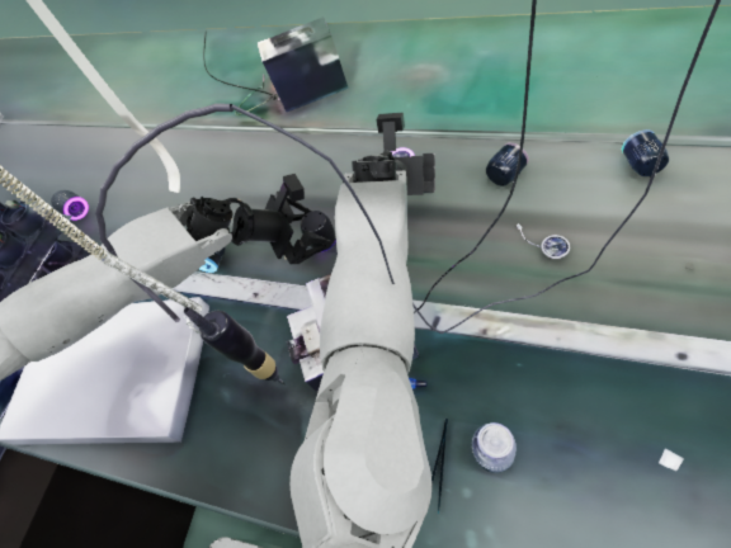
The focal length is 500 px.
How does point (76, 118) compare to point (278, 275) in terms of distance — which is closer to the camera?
point (278, 275)

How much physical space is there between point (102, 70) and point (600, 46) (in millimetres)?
1381

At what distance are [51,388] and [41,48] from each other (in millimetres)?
1324

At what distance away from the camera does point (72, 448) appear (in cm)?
88.9

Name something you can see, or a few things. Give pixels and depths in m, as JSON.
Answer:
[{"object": "ribbed cylinder", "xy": [501, 440], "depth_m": 0.656}, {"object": "power supply box", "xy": [287, 65], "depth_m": 1.108}, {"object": "black electric screwdriver", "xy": [225, 341], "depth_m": 0.584}]

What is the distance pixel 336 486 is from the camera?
39.7 cm

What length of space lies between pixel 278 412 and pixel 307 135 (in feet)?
2.117

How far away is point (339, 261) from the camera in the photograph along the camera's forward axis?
591mm

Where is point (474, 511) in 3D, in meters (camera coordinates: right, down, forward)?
(0.151, 0.331, 0.689)

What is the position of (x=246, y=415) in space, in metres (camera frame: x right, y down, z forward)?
(-0.200, 0.239, 0.841)

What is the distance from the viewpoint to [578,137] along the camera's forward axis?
3.169ft

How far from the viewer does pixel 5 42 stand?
1.755 meters

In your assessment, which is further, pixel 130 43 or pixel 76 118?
pixel 130 43

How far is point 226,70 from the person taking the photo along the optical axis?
1.357 meters

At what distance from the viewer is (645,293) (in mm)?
787

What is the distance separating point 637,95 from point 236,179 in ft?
2.828

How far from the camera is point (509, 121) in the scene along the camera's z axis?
3.371ft

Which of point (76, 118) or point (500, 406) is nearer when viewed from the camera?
point (500, 406)
